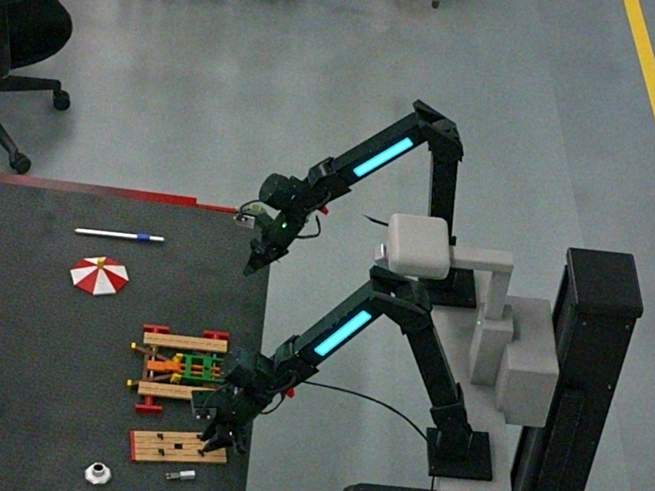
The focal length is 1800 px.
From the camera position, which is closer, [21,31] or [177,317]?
[177,317]

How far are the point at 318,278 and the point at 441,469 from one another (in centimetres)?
179.5

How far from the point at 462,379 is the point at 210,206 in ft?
2.521

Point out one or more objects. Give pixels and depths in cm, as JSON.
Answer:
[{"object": "brown trestle", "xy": [140, 350], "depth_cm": 354.7}, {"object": "bench", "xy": [169, 338], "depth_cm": 357.0}, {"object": "canopy", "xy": [89, 274], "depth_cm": 369.6}]

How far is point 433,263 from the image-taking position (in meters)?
3.310

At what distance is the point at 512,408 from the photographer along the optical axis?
347.9 centimetres

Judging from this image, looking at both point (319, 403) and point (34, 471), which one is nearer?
point (34, 471)

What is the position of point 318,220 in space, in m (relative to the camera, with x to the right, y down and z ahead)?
(-0.018, -0.049, 3.566)

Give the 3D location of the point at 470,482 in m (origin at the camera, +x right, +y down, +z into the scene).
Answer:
(0.264, 0.439, 3.326)

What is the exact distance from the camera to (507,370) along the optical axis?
11.227 ft

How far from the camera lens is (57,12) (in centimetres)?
519.4

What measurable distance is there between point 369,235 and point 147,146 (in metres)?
0.748

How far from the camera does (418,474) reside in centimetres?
451.9

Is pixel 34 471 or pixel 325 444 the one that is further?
pixel 325 444

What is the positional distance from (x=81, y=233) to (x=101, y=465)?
700 mm

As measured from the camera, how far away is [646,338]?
504.7 cm

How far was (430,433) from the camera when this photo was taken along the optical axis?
339.5cm

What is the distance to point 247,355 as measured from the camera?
3.214 metres
